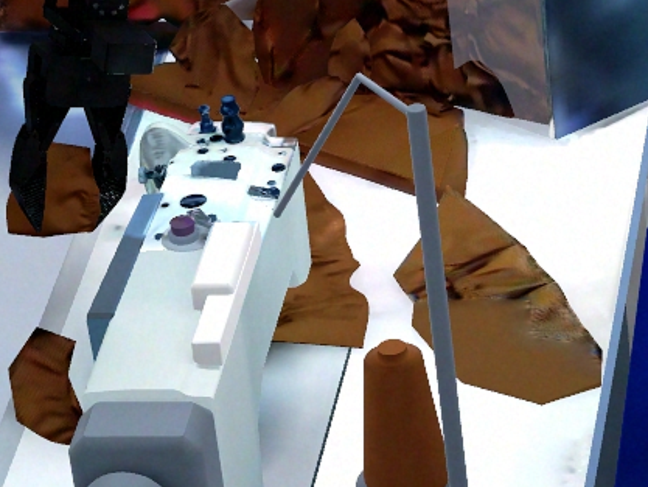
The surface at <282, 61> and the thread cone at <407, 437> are 1.1 metres apart.
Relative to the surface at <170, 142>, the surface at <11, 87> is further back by 0.7 metres.
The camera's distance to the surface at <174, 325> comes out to 3.4 metres.
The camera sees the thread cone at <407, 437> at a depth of 3.1 metres.
